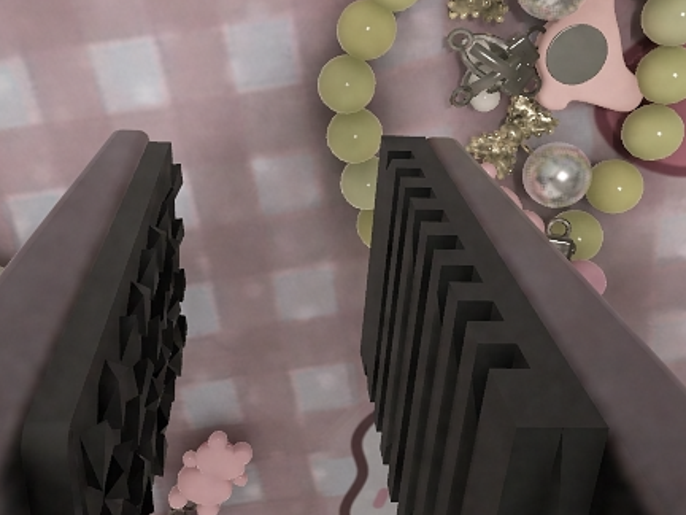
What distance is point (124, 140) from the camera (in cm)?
5.9

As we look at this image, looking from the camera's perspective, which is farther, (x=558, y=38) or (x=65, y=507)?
(x=558, y=38)

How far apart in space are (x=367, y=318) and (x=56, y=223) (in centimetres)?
3.5

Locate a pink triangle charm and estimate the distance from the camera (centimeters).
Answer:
(580, 67), 11.9 centimeters

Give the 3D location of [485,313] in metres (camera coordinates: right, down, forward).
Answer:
(0.008, 0.003, 0.040)

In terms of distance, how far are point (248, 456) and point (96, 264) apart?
11.9 cm

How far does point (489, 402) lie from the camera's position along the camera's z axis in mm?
34

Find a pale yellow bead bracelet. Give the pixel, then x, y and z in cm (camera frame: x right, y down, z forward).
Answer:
[667,23], at (5.1, -3.7, 11.4)

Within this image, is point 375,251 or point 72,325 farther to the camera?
point 375,251

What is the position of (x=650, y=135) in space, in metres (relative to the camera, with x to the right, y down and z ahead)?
(0.051, -0.021, 0.122)

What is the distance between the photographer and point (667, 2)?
0.371 ft

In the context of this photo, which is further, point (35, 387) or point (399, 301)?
point (399, 301)

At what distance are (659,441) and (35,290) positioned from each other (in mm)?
31

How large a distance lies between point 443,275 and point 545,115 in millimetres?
89

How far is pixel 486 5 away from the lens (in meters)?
0.114

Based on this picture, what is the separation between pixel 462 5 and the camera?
0.115m

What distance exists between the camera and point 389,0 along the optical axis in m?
0.108

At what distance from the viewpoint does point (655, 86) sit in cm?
11.9

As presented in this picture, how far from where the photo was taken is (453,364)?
4.1 cm
